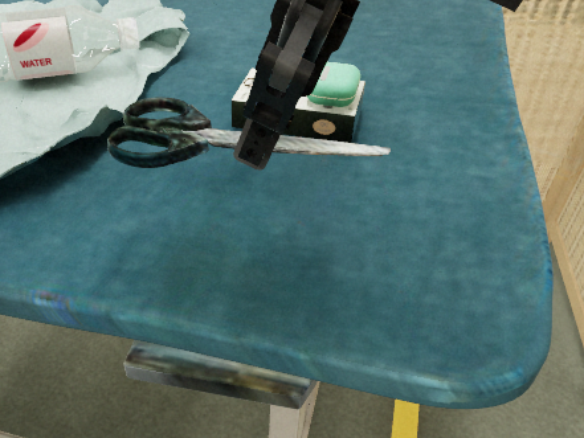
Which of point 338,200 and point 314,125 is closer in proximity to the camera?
point 338,200

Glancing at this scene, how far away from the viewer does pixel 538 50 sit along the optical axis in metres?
1.285

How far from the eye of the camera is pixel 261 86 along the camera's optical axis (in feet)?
0.937

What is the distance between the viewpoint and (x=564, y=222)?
149.8 cm

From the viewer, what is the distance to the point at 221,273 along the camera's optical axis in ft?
1.275

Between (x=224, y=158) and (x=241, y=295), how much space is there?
0.536 feet

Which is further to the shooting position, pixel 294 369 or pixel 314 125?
pixel 314 125

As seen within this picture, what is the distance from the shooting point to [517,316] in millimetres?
372

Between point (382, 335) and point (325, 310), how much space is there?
3.8 cm

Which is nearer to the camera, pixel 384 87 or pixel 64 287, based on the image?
pixel 64 287

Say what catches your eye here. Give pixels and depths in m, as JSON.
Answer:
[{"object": "black handled scissors", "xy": [175, 131], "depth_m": 0.369}]

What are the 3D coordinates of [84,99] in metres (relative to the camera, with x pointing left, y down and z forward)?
(0.205, -0.117, 0.560)

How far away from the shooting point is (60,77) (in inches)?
23.77

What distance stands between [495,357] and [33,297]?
0.957 ft

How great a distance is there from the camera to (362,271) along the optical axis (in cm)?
39.7

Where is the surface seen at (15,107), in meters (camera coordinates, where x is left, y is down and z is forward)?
(0.268, -0.107, 0.542)

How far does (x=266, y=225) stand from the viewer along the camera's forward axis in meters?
0.430

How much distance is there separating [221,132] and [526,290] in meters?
0.224
